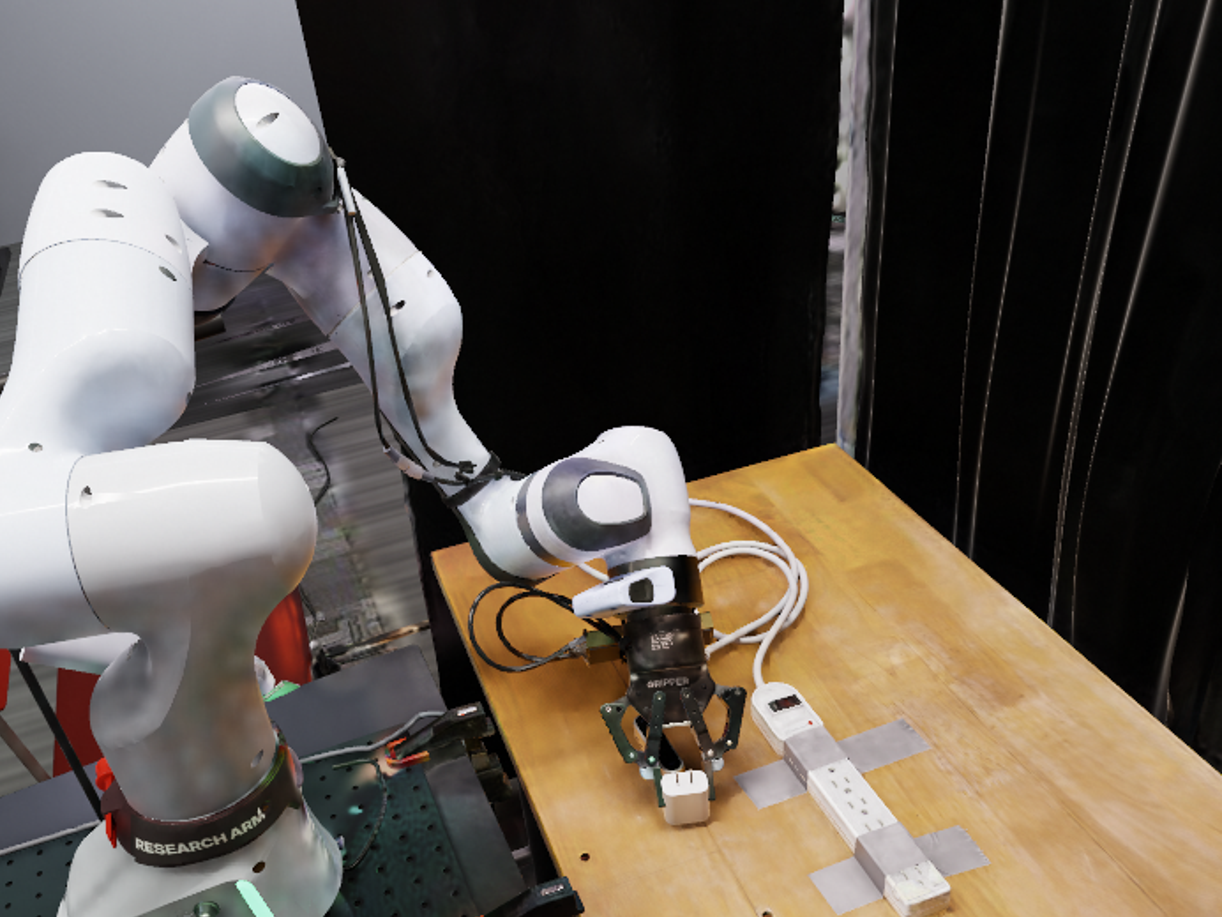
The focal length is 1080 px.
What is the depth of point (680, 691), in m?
1.007
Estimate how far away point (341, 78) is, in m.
1.115
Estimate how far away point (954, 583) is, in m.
1.255
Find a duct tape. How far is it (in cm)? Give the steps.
Position in the image: (869, 857)
Opposite edges: (816, 885), (969, 834)
Apparent size = sqrt((969 - 816)^2 + (885 - 834)^2) = 161 px
Actual size: about 15.0 cm
Depth = focal length * actual size / apparent size = 1080 * 15.0 / 161 = 100.6 cm
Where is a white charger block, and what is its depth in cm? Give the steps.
Position in the image: (687, 790)
Opposite edges: (683, 772), (688, 823)
Apparent size = sqrt((688 - 683)^2 + (823 - 772)^2) = 51 px
Actual size: about 4.8 cm
Depth = focal length * actual size / apparent size = 1080 * 4.8 / 51 = 101.6 cm
